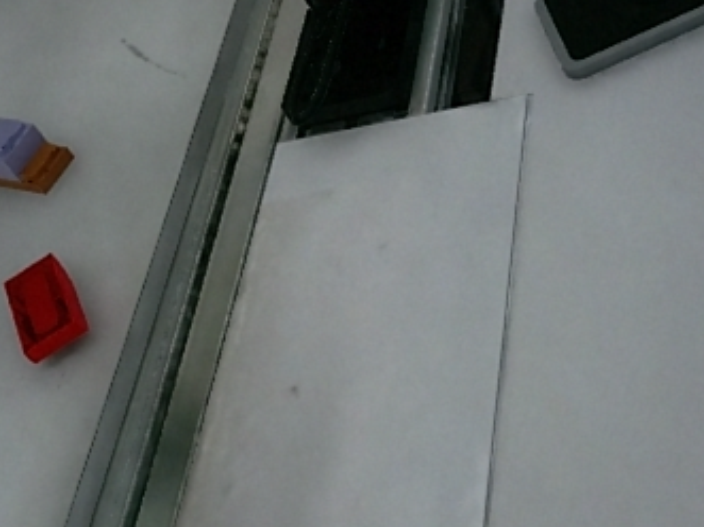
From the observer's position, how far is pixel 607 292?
1.970ft

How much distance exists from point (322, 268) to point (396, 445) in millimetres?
123

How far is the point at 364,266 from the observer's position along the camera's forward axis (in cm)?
67.3

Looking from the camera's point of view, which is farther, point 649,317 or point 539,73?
point 539,73

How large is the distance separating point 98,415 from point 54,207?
18.0 cm

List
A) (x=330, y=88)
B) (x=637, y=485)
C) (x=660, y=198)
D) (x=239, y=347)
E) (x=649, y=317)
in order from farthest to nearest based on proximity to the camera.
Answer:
(x=330, y=88) > (x=239, y=347) > (x=660, y=198) > (x=649, y=317) > (x=637, y=485)

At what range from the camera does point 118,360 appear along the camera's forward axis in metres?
0.712

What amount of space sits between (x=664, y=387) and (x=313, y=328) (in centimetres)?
18.0

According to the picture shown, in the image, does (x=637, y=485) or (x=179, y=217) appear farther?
(x=179, y=217)

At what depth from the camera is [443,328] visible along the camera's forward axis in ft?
2.053

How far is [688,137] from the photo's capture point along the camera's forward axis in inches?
25.15

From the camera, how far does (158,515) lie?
0.657 meters

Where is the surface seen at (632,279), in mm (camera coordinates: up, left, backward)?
(-7, -123, -599)

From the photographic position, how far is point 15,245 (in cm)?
81.5

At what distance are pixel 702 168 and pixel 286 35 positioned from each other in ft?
1.098

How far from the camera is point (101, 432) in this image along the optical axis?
690mm

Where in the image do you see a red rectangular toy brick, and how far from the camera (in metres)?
[52, 328], 0.716 metres

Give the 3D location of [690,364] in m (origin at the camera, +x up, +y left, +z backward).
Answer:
(-0.041, -0.138, -0.559)
